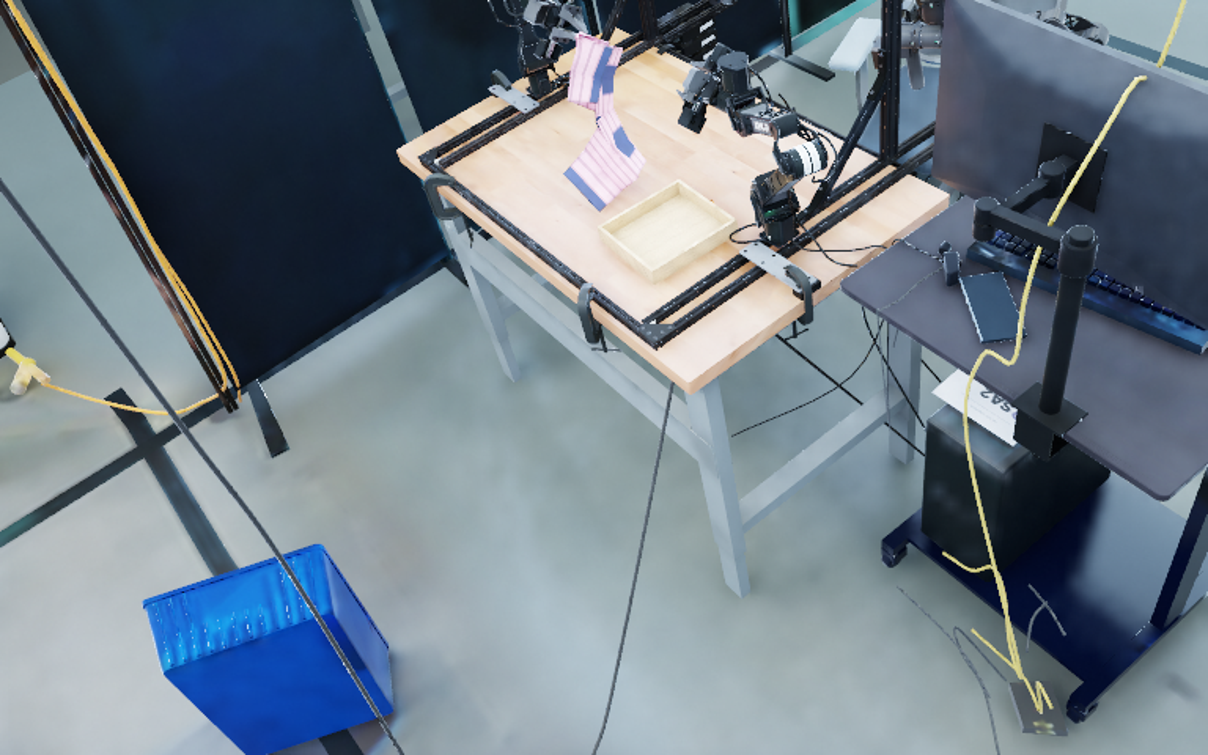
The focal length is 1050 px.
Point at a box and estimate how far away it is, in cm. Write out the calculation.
Location: (666, 216)
Edges: (623, 257), (713, 201)
Span in the image = sqrt((713 - 623)^2 + (257 - 201)^2) = 106 px
Real span ≈ 24.5 cm
Depth = focal length * real span / span in the image = 1050 * 24.5 / 106 = 242.7 cm
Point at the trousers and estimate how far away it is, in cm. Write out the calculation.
Location: (620, 159)
Edges: (602, 210), (611, 45)
Span in the image = sqrt((611 - 602)^2 + (210 - 45)^2) = 165 px
Real span ≈ 37.8 cm
Depth = focal length * real span / span in the image = 1050 * 37.8 / 165 = 240.5 cm
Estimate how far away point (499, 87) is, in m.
2.902
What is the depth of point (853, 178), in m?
2.360
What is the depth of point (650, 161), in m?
2.582
